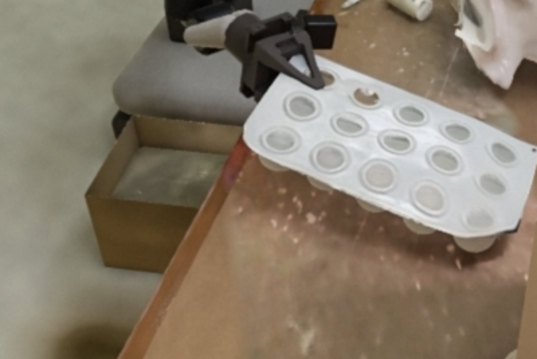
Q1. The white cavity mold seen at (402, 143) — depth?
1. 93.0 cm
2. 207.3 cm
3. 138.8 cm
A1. 1

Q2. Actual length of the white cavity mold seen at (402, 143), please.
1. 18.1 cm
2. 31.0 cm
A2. 2

